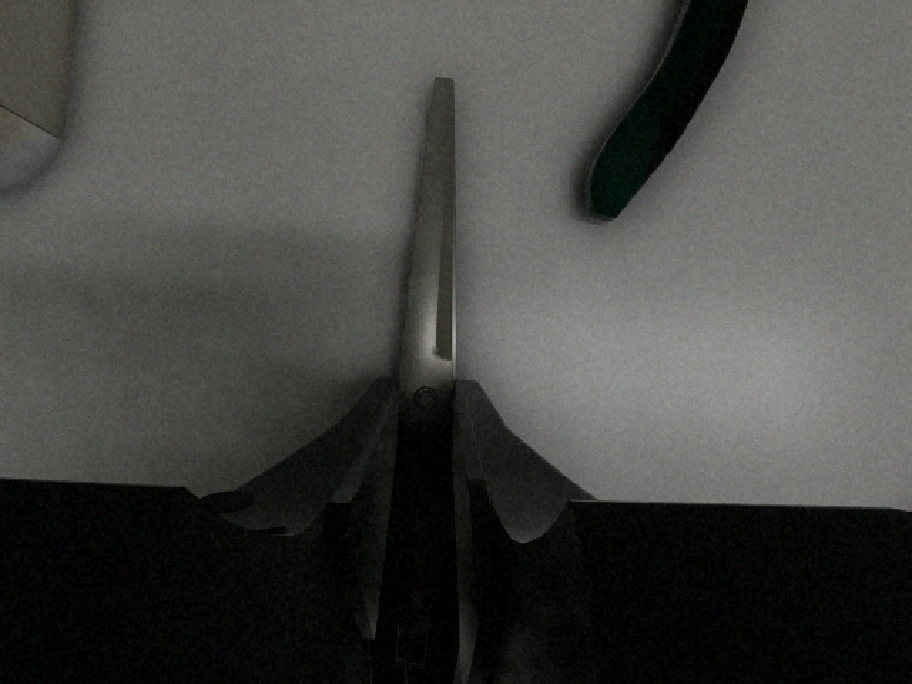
how far do the fingers have to go forward to get to the green handled cutting pliers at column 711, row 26
Measure in millimetres. Use a full sentence. The along-axis distance from the fingertips to the green handled cutting pliers works out to 60 millimetres.
How far left/right must the TCP travel to sit in line with the green handled cutting pliers, in millimetres? Use a full sentence. To be in line with the green handled cutting pliers, the fingertips should slide 60 millimetres right.
Tell me if the point at column 297, row 193 is further right than the fingers. Answer yes or no. No
